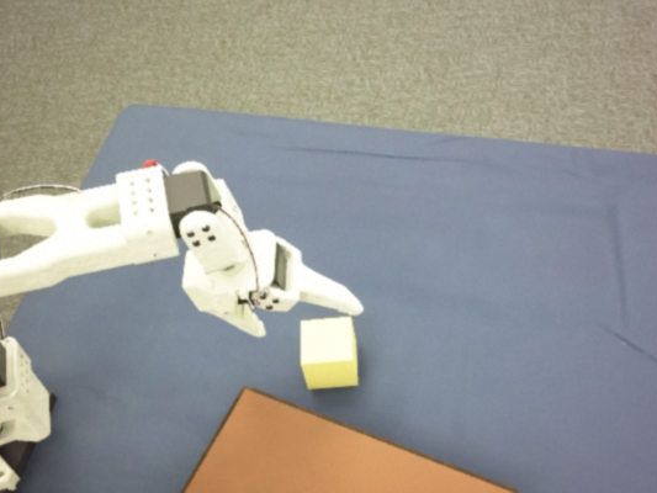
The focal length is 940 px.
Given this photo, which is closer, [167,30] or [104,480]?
[104,480]

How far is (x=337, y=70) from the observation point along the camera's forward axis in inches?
81.15

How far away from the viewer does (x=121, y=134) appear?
0.964 m

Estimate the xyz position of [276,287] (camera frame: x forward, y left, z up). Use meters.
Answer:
(0.636, 0.035, -0.028)

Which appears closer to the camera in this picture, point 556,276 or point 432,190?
point 556,276

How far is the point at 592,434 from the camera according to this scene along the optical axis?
0.705 meters

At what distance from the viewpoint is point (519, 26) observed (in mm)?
2074

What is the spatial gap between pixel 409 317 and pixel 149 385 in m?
0.222

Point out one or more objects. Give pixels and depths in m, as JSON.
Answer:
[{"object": "yellow block", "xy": [333, 339], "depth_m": 0.737}]

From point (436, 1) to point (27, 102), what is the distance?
953 millimetres

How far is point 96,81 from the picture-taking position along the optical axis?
2.139 m

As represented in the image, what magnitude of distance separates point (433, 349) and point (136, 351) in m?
0.251

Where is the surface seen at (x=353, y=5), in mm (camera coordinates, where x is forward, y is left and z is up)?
(2189, -57, 559)

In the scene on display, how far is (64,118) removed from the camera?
207.8cm

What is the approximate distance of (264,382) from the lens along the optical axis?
2.520 ft

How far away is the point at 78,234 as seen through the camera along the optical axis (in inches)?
22.45

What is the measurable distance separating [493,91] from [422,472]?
1.415m

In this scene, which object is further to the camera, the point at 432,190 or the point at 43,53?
the point at 43,53
